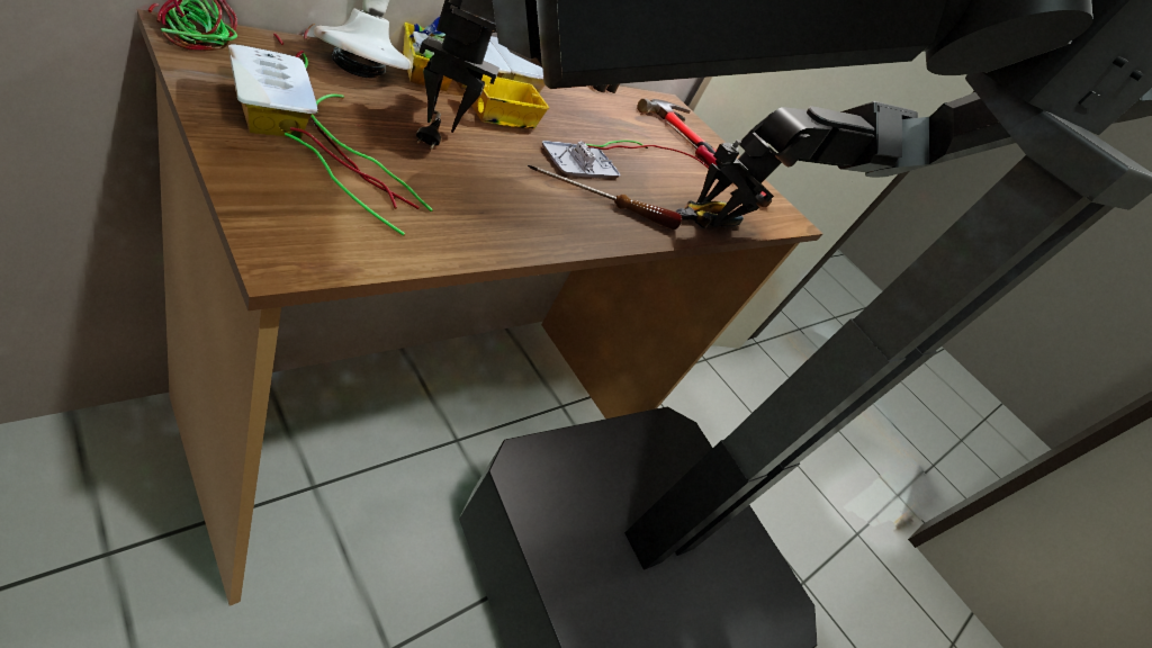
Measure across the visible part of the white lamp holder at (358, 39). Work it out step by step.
Physical size ≈ 8.7 cm
Edges: (335, 62), (387, 34)
Size in the image = √((387 − 335)² + (62 − 34)²) = 59 px
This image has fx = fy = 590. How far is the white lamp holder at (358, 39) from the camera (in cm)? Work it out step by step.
Depth = focal length × physical size ÷ size in the image = 590 × 8.7 ÷ 59 = 87.0 cm
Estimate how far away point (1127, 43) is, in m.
0.572
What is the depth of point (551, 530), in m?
1.134
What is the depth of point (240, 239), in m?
0.556
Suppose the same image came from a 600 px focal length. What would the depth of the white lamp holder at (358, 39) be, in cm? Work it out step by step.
Depth = focal length × physical size ÷ size in the image = 600 × 8.7 ÷ 59 = 88.5 cm
